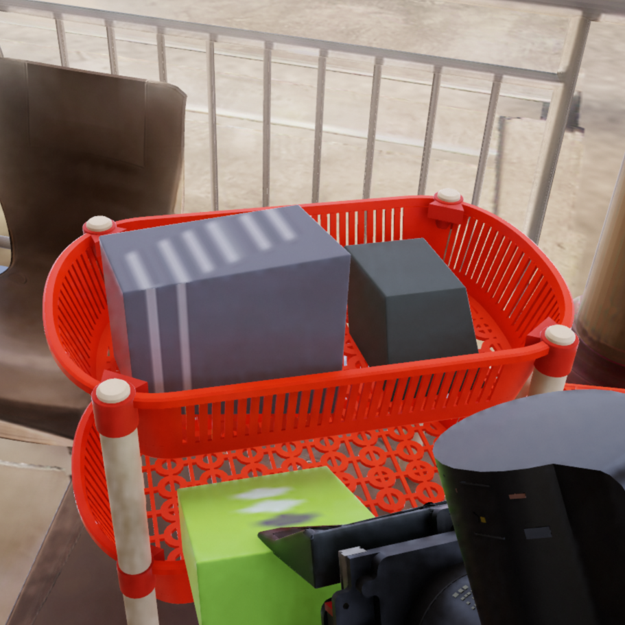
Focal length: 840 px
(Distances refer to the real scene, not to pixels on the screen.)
Distance from the spot at pixel (x=311, y=599) to the spot at pixel (x=370, y=566)?
Just about 7.9 cm.
Depth-wise, how much farther is the spot at pixel (x=36, y=199) than the spot at pixel (x=252, y=400)?
Around 109.6 cm deeper.
Tell me the distance from the viewpoint to the spot at pixel (x=328, y=499).
Its depth is about 44.4 cm.
between the spot at pixel (x=179, y=492) and the spot at pixel (x=370, y=566) which is further from camera
Probably the spot at pixel (x=179, y=492).
Depth estimate for the spot at pixel (x=233, y=470), please.
Close to 68.8 cm.
Checking: how far is the spot at pixel (x=311, y=599) from my camera right now?
Somewhere near 37.5 cm.
Between the spot at pixel (x=36, y=199) and the spot at pixel (x=233, y=470), how far is it?
Roughly 105.2 cm in a straight line.
need distance the spot at pixel (x=179, y=492) to the spot at pixel (x=252, y=400)
They're about 6.8 cm apart.
